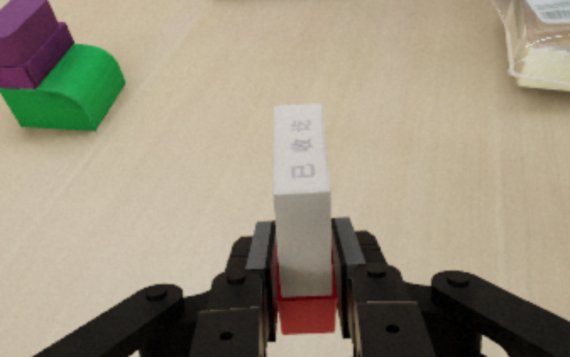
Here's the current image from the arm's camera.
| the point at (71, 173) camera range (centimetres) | 34 |
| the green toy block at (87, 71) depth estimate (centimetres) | 36 |
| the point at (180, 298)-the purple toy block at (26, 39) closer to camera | point at (180, 298) |
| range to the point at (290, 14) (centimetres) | 47 |
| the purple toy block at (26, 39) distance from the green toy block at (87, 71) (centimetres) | 5 |
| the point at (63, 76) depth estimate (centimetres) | 35 |
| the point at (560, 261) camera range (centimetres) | 26 |
